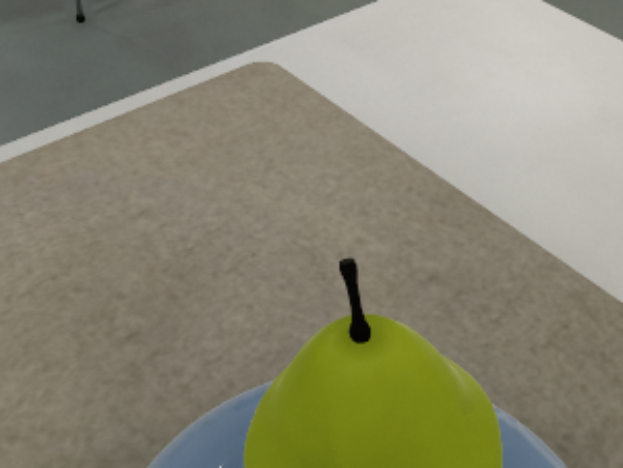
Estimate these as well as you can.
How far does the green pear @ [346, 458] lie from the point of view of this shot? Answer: 199 millimetres
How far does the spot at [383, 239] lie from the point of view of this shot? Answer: 470 millimetres
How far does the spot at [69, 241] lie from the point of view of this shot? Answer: 473 millimetres
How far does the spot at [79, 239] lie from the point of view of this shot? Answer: 474 millimetres
